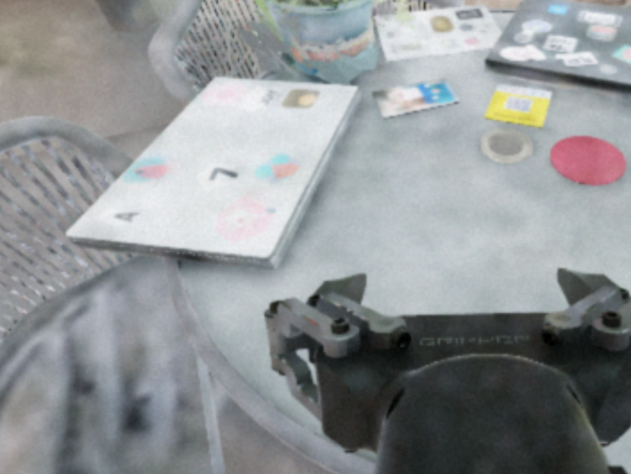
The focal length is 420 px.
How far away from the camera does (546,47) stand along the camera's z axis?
573mm

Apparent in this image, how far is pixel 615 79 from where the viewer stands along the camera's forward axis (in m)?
0.49

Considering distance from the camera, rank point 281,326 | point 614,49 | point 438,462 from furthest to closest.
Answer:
point 614,49 > point 281,326 > point 438,462

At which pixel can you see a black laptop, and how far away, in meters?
[617, 43], 0.536 meters

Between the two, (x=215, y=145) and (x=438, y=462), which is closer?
(x=438, y=462)

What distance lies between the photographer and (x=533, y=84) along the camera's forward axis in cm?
56.1

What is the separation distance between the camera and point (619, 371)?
0.09 meters

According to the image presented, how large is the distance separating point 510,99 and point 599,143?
5.83 inches

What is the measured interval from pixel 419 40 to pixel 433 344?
713 mm

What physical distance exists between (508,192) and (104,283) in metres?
0.79

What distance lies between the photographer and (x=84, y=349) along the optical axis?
34.09 inches

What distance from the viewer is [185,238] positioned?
484mm

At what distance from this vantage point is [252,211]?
48.7 cm

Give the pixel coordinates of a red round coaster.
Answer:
(610, 167)

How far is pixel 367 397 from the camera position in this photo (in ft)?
0.35

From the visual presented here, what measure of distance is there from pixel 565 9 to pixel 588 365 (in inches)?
30.54

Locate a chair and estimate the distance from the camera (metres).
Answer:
(106, 440), 0.743 metres

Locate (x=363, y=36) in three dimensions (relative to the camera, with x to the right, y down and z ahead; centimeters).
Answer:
(8.7, -29.9, 63.8)

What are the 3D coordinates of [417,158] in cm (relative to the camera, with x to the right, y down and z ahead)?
(13.7, -10.0, 51.4)

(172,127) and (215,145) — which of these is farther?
(172,127)

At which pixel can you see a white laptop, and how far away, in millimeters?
(270, 174), 523 millimeters
